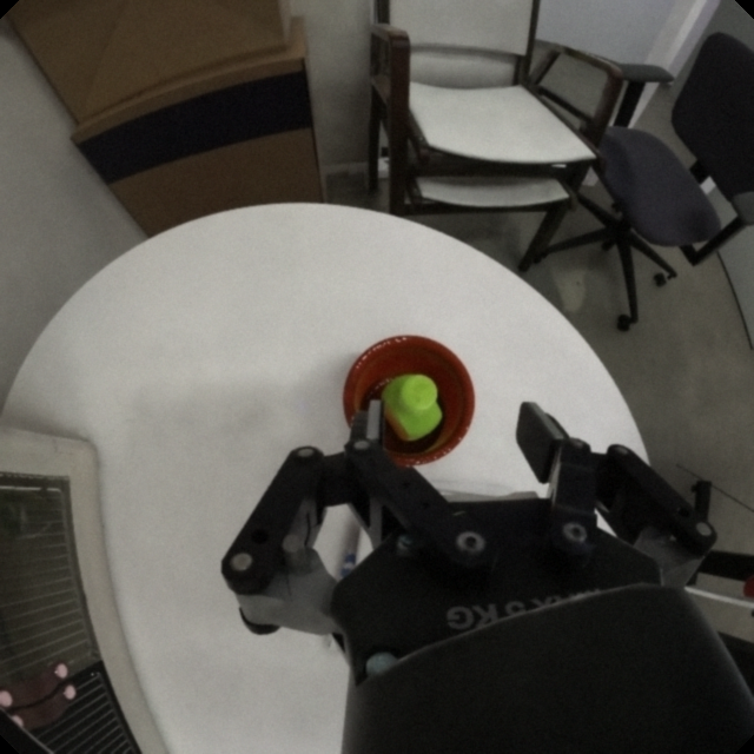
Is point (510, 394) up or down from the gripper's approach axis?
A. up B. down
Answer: B
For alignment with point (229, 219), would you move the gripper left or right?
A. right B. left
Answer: B
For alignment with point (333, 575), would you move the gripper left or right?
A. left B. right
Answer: A
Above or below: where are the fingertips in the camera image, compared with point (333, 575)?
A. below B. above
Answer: B
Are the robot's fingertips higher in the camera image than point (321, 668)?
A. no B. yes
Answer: B
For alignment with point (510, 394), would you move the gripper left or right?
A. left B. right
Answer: B
